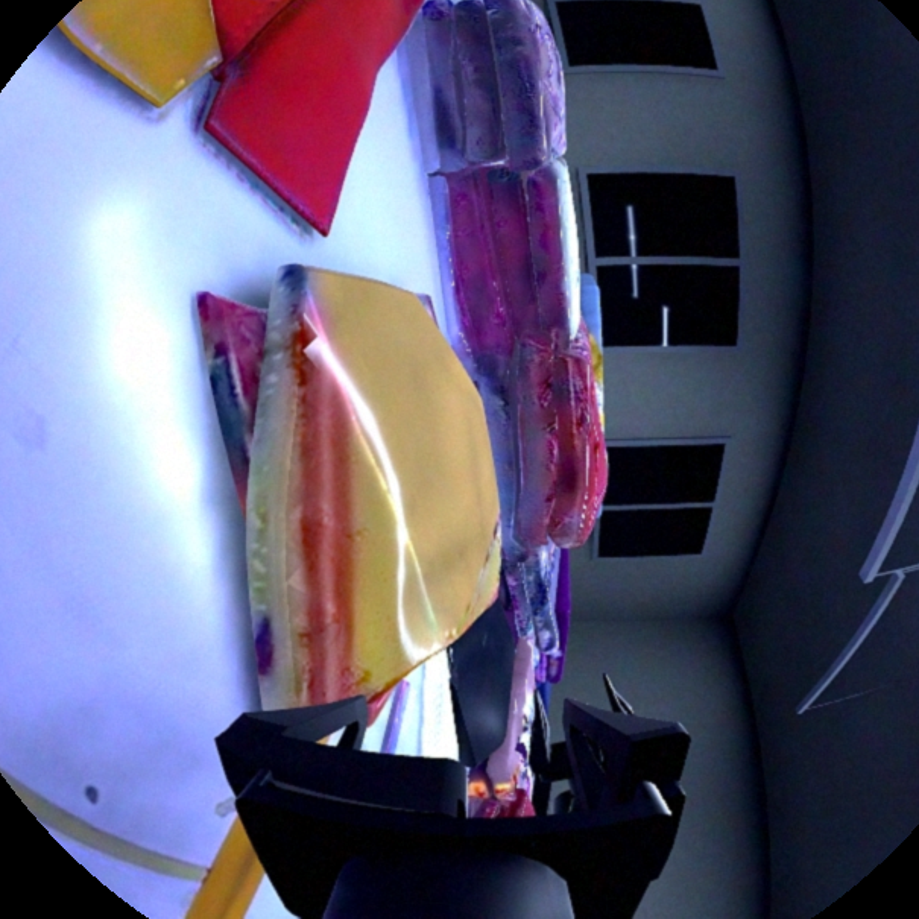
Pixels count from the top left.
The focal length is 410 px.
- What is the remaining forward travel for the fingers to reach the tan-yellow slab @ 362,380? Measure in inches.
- 1.6 in
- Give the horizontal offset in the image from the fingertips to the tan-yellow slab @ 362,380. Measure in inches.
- Left 2.2 in
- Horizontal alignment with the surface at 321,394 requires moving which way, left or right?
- Left
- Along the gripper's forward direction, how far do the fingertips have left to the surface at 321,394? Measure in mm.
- 20 mm
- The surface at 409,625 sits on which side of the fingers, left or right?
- Left
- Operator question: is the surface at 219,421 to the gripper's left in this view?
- Yes
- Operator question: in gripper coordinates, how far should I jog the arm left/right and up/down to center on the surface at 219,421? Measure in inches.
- Left 4.8 in and up 5.2 in
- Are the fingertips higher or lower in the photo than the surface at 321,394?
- Lower
